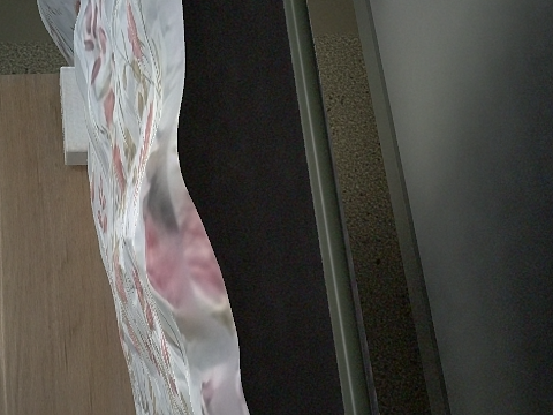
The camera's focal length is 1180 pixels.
The depth of the point at x=54, y=295 is 158 centimeters.
The distance from the point at x=112, y=182 to the point at x=400, y=337 is 147 centimeters.
The estimated depth of the point at x=277, y=163 from the camera is 101 centimeters.
The camera sees the point at x=112, y=182 at a depth of 118 centimeters.
